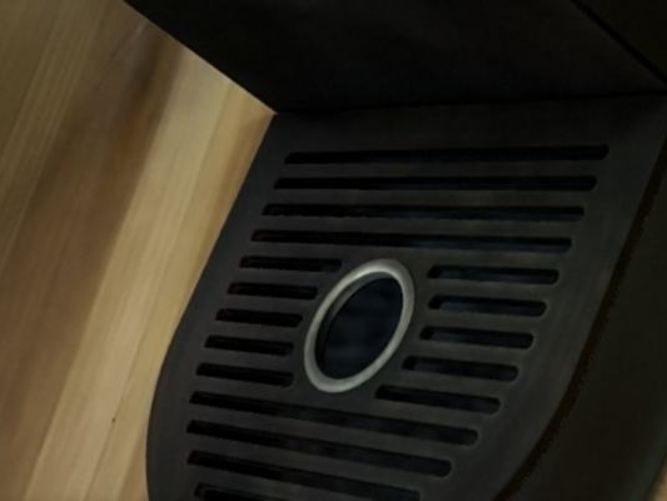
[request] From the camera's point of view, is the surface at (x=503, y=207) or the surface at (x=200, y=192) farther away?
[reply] The surface at (x=200, y=192).
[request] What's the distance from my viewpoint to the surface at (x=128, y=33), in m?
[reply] Approx. 0.588 m.
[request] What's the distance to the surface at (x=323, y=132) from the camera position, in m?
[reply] Approx. 0.428 m.
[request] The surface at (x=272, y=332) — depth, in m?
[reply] Approx. 0.405 m.
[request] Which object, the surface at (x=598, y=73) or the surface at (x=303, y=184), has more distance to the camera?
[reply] The surface at (x=303, y=184).
